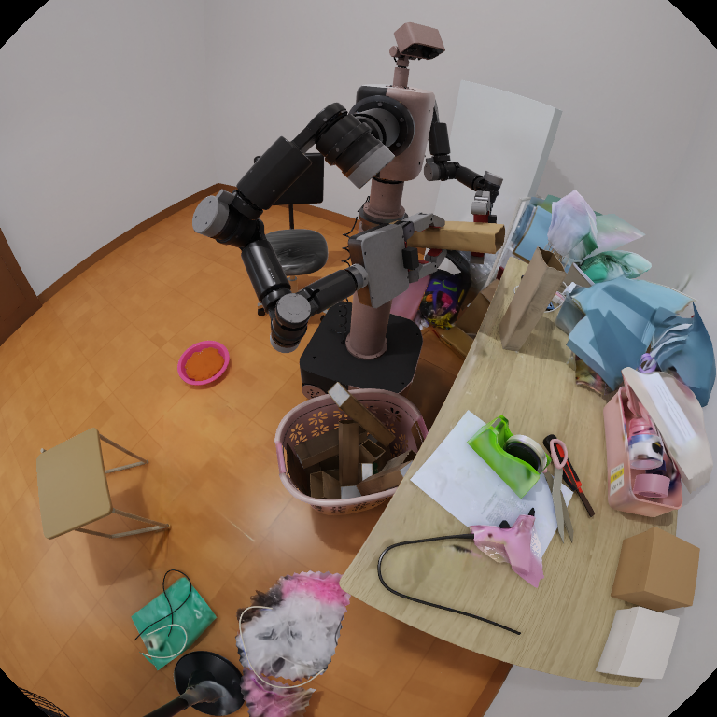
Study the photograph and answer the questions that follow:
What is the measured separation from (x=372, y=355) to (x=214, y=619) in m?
1.306

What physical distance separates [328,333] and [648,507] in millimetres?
1388

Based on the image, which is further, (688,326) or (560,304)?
(560,304)

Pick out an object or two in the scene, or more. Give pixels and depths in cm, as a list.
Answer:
- crumpled plastic bag (312, 611): 83.9 cm
- standing fan (204, 672): 70.2 cm
- white box (623, 616): 35.6 cm
- pink plastic basket (326, 403): 107.1 cm
- green plastic bag (177, 631): 81.0 cm

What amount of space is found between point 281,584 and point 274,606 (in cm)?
8.7

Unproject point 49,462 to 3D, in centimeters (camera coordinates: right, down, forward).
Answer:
(-112.7, 37.9, 76.3)

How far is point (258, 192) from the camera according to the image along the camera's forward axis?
1.658ft

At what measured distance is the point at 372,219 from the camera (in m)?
0.955

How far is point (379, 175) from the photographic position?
79.0cm

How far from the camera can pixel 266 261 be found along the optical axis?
56.7 cm

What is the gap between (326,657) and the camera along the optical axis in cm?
74.5

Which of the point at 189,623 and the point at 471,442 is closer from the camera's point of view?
the point at 471,442

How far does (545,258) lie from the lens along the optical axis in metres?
0.684

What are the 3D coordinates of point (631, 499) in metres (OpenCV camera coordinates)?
(0.589, 0.303, 0.483)

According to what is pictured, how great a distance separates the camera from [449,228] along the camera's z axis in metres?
0.686

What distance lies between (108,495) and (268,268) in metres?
0.888

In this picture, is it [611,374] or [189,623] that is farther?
[189,623]

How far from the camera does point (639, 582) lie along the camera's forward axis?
14.01 inches
